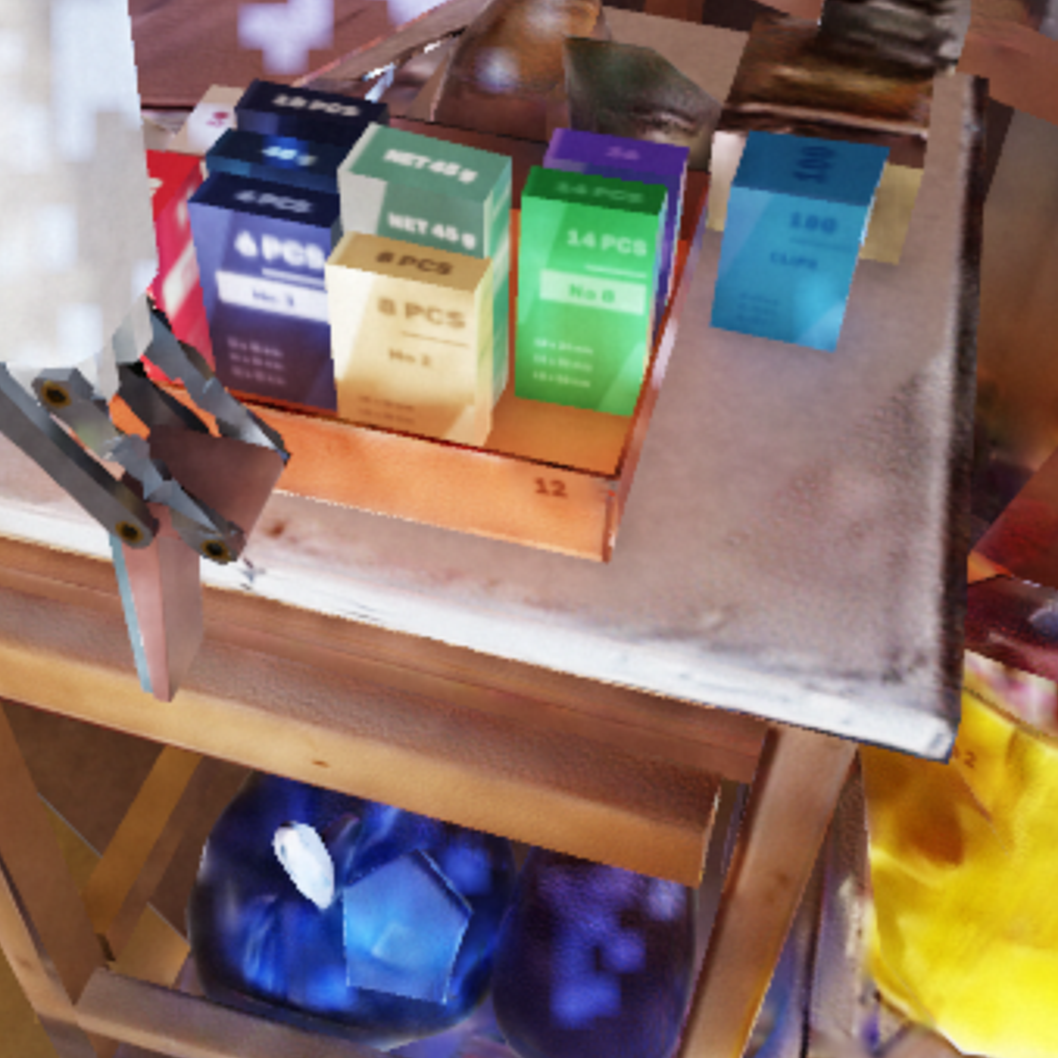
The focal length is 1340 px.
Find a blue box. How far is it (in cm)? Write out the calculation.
Pixel: (806, 220)
Endpoints: (774, 339), (816, 137)
Span in pixels = √((816 − 774)² + (339 − 137)²) = 206 px
Real span ≈ 8.8 cm
Depth = focal length × real span / span in pixels = 1340 × 8.8 / 206 = 57.2 cm
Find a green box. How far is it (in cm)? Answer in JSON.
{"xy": [479, 191], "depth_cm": 45.6}
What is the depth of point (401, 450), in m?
0.47
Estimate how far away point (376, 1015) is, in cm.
87.4
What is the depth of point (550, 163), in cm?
50.5
